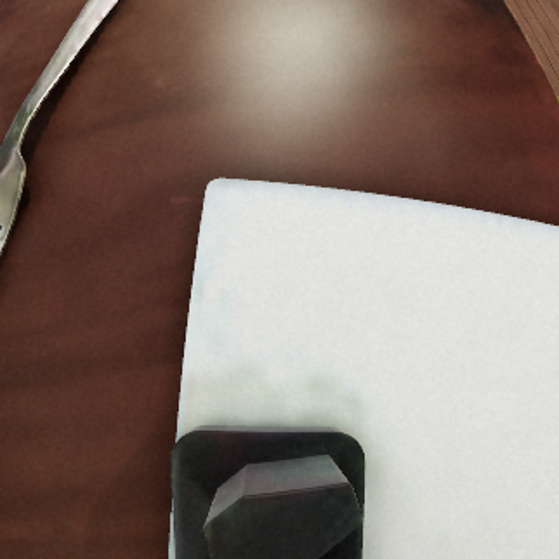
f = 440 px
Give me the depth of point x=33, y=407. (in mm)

roughly 149 millimetres

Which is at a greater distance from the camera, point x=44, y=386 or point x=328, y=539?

point x=44, y=386

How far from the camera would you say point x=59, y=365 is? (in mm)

roughly 153 millimetres

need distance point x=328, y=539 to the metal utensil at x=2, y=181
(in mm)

roughly 178 millimetres

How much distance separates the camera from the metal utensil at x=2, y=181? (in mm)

roughly 159 millimetres

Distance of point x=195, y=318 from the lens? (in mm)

roughly 150 millimetres

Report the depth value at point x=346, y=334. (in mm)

roughly 150 millimetres

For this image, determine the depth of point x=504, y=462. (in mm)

roughly 142 millimetres

